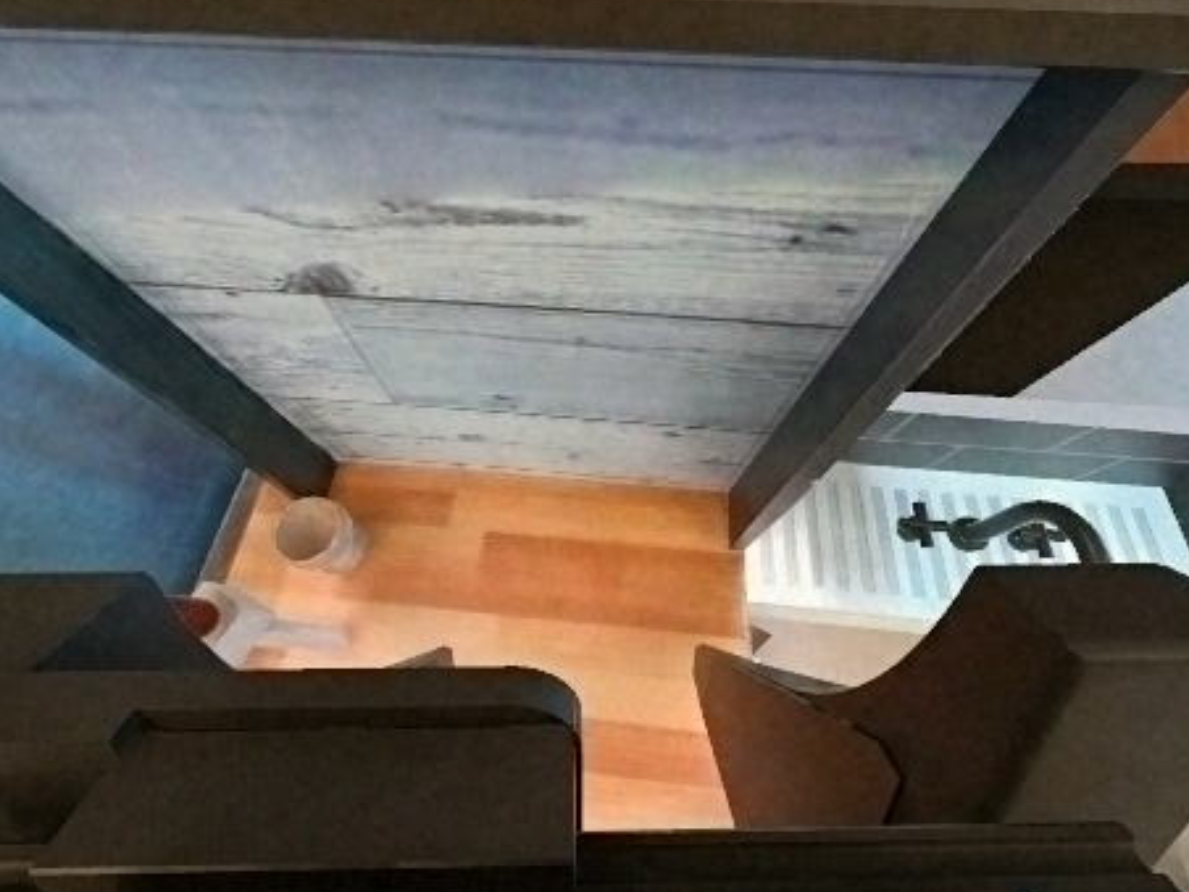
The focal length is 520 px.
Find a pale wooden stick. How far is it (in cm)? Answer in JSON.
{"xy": [330, 640], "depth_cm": 35.3}
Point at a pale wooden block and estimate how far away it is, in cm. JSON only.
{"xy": [243, 606], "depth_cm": 25.4}
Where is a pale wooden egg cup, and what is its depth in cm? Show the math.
Pixel: (298, 545)
Opposite edges: (278, 517), (362, 559)
Span in the image = √((362 - 278)² + (559 - 517)²) = 94 px
Actual span ≈ 6.9 cm
Distance from the camera = focal length · actual span / span in the image = 520 · 6.9 / 94 = 38.2 cm
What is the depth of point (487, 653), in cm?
37.5
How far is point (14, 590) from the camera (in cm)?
4.5
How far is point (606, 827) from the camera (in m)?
0.329
